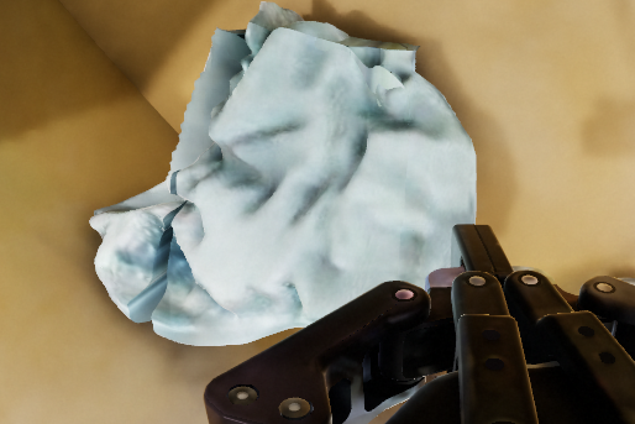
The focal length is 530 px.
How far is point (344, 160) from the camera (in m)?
0.220
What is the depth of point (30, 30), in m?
0.248
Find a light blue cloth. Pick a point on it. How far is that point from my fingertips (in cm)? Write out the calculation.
Where the fingertips would meet: at (469, 251), depth: about 17.4 cm
Light blue cloth: at (347, 204), depth: about 21.7 cm
Forward = object depth - fingertip depth = 21.7 - 17.4 = 4.3 cm
Right of the fingertips: about -4.3 cm
Down from the fingertips: about -1.6 cm
Total distance = sqrt(forward^2 + right^2 + down^2) = sqrt(4.3^2 + (-4.3)^2 + (-1.6)^2) = 6.3 cm
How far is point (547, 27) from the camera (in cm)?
23.2
